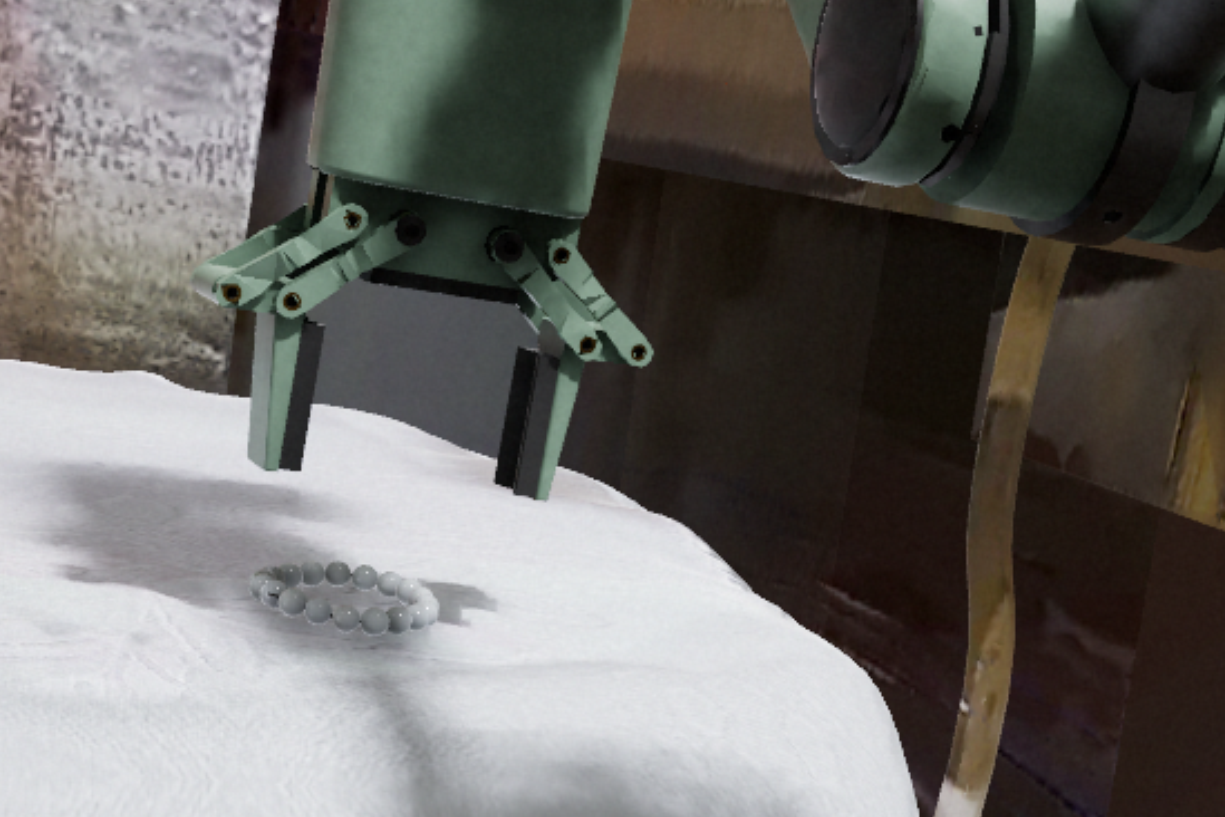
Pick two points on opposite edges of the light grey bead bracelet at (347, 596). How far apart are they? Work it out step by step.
Physical span ≈ 6.5 cm
Edges: (250, 582), (439, 611)
Span in pixels = √((439 − 250)² + (611 − 582)²) = 191 px
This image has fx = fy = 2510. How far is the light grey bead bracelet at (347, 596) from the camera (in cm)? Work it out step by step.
Depth = focal length × physical span ÷ span in pixels = 2510 × 6.5 ÷ 191 = 85.4 cm
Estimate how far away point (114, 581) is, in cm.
86.9
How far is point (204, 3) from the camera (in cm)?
174.4
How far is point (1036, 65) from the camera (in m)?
0.603
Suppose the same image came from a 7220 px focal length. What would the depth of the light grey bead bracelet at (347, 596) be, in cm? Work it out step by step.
Depth = focal length × physical span ÷ span in pixels = 7220 × 6.5 ÷ 191 = 245.7 cm
